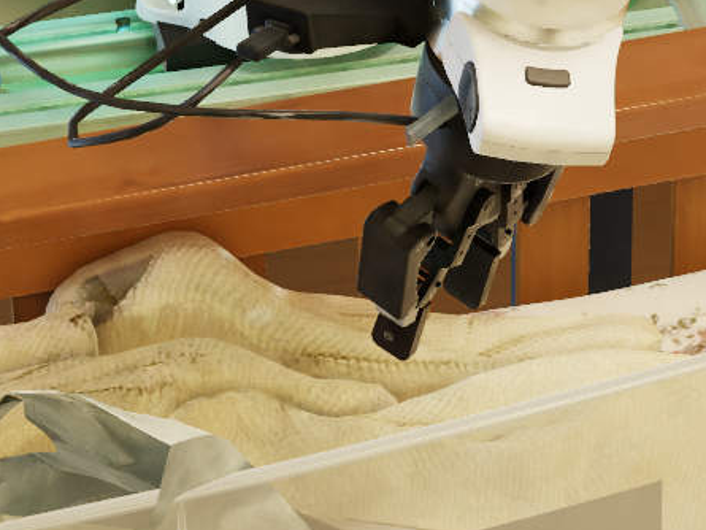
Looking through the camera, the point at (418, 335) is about 8.2 ft away.
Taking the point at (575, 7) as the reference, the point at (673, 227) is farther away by 1.7 ft.
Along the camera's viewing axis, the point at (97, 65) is 9.5 ft out.
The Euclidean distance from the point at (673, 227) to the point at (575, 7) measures 1.7 ft.
